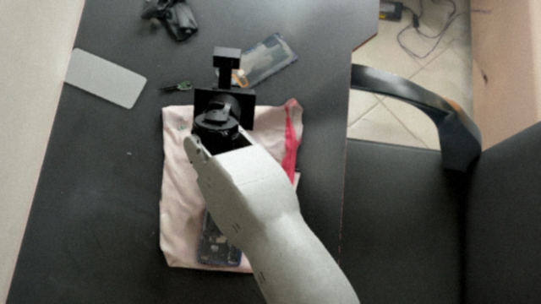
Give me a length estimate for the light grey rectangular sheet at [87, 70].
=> 15.7 cm
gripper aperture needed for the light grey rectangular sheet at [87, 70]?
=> 7.5 cm
